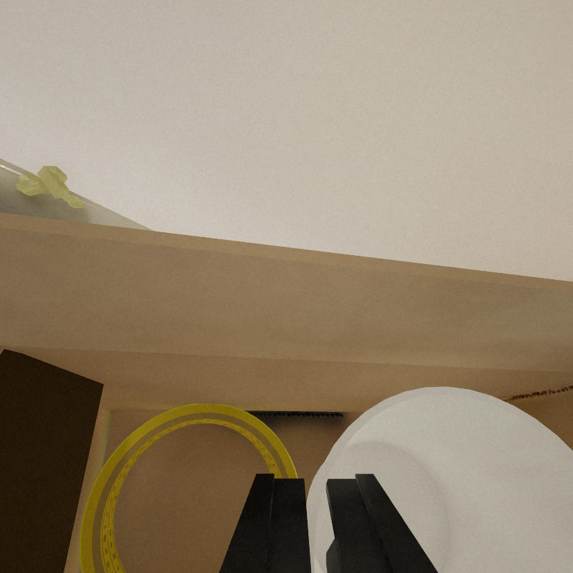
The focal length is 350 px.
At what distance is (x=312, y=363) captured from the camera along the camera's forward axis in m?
0.103

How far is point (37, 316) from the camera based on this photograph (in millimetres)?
68

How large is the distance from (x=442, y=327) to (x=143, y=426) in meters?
0.153

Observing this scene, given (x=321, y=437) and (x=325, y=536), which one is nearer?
(x=325, y=536)

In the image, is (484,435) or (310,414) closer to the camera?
(484,435)

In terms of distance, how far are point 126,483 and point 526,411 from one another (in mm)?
199

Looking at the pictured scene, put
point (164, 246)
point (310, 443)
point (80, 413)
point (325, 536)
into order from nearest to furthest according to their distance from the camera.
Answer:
point (164, 246) < point (80, 413) < point (325, 536) < point (310, 443)

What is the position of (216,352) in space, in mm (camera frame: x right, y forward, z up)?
(-18, 90, -17)

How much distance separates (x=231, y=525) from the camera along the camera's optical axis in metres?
0.189

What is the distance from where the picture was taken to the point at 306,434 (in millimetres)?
218

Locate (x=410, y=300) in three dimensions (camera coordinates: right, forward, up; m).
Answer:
(0.023, 0.065, -0.003)

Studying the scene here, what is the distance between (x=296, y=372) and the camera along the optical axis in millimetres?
114

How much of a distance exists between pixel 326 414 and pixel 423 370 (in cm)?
12.6

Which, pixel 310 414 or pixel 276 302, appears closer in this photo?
pixel 276 302

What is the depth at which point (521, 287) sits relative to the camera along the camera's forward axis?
0.061 m

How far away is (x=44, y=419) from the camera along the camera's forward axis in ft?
0.320

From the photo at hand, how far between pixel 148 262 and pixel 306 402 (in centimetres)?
15.0

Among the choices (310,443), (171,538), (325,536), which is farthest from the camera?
(310,443)

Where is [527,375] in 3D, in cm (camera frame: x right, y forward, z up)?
(8.5, 12.3, -3.1)

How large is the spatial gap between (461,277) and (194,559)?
201 mm

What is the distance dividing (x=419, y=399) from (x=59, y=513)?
0.357 feet

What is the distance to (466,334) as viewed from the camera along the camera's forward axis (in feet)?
0.270

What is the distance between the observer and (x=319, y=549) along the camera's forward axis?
0.134m
